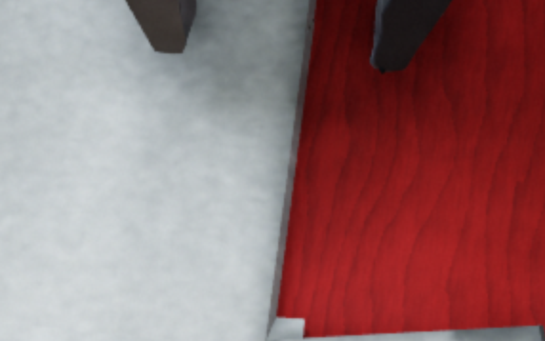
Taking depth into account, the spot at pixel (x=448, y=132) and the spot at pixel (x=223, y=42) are 46 millimetres apart.
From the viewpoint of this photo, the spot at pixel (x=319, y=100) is 542 millimetres away.
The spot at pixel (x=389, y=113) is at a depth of 540 millimetres.
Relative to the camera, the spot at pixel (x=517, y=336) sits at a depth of 509 millimetres.
